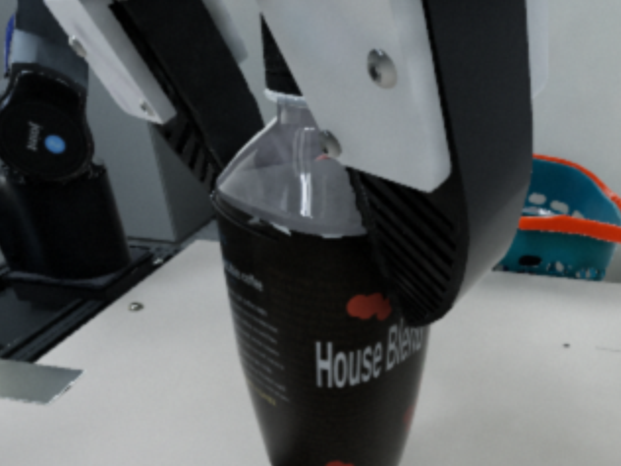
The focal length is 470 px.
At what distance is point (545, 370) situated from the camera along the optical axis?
0.303m

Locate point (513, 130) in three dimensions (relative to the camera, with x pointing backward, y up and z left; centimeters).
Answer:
(-8.9, 1.7, -3.9)

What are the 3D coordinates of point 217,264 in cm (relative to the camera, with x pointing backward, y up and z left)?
(-49.7, -4.5, 8.3)

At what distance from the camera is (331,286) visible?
0.129 metres

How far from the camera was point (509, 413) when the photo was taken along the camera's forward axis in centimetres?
26.4

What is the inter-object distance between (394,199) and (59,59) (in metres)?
0.367

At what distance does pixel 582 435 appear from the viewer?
0.241 metres

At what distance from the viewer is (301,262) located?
130 mm

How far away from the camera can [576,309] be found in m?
0.379

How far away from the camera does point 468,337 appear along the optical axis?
34.9cm

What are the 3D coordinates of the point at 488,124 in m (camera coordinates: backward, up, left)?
(-0.084, 0.017, -0.032)

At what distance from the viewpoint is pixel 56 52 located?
40.8cm

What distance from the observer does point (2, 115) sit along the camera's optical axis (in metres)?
0.387
